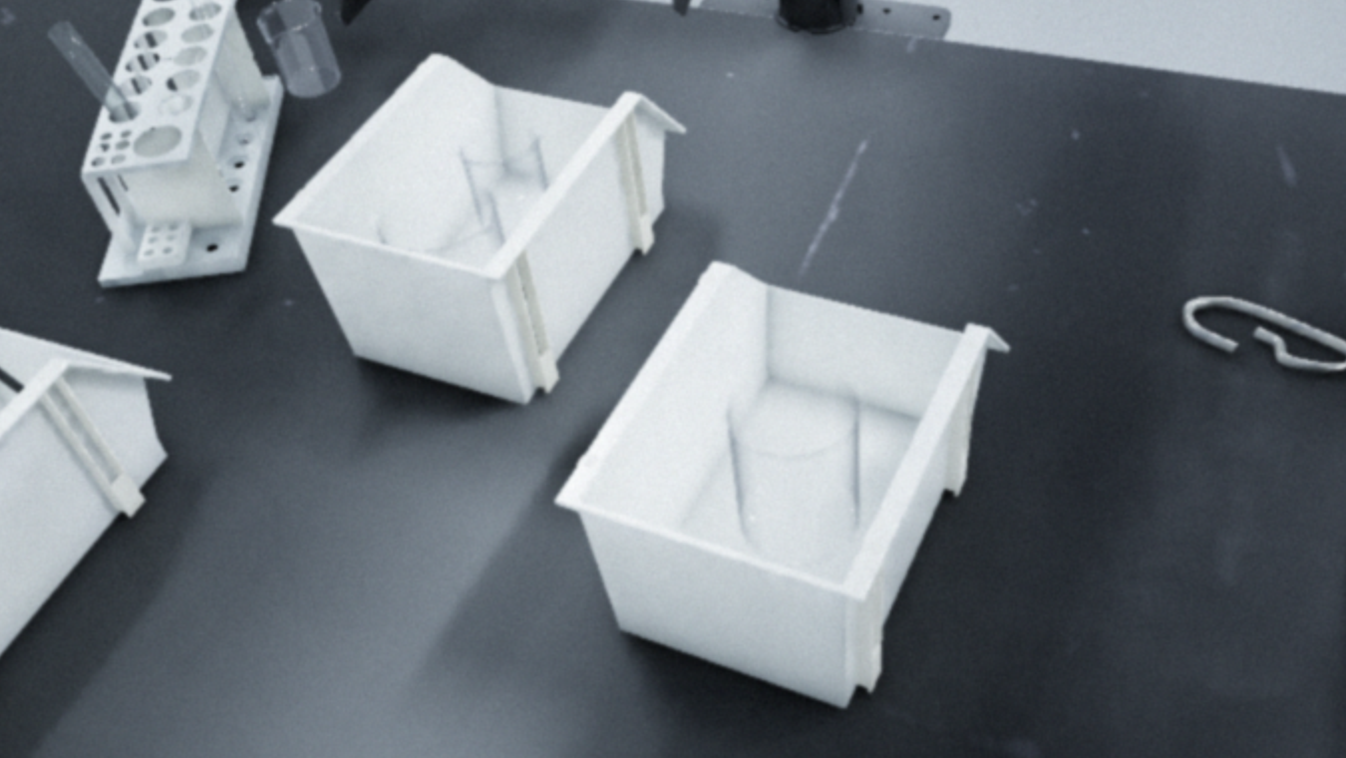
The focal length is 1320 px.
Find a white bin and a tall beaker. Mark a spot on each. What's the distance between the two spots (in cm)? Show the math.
White bin: pixel (657, 453), depth: about 67.3 cm
Tall beaker: pixel (802, 437), depth: about 71.6 cm
Gap across the image: about 7.8 cm
Depth gap = 71.6 - 67.3 = 4.3 cm
Distance = sqrt(gap across the image^2 + depth gap^2) = sqrt(7.8^2 + 4.3^2) = 8.9 cm
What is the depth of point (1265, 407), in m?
0.748
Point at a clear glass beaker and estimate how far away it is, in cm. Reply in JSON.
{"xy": [316, 64], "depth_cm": 100.6}
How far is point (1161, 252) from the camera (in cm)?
83.4
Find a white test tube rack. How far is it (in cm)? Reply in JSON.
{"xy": [164, 208], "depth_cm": 90.7}
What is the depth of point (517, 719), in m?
0.666
